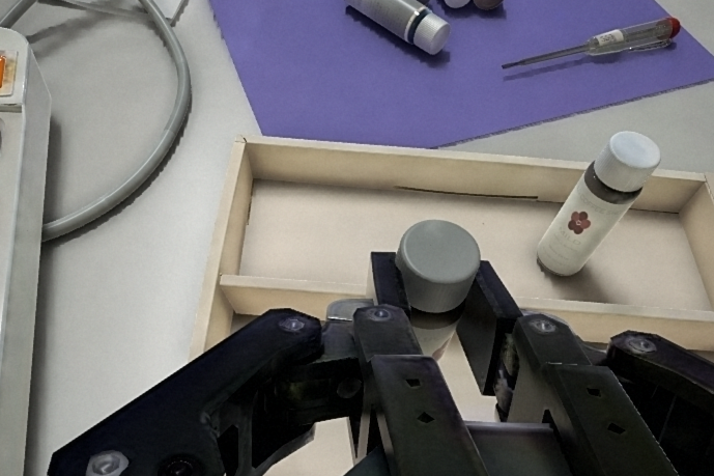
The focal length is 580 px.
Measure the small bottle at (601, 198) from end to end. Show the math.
Actual size ≈ 7.8 cm
Edges: (552, 272), (643, 135)
Size in pixels = √((643 - 552)² + (272 - 135)²) = 164 px
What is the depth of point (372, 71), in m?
0.37
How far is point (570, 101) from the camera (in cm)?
36.9
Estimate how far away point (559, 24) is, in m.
0.41
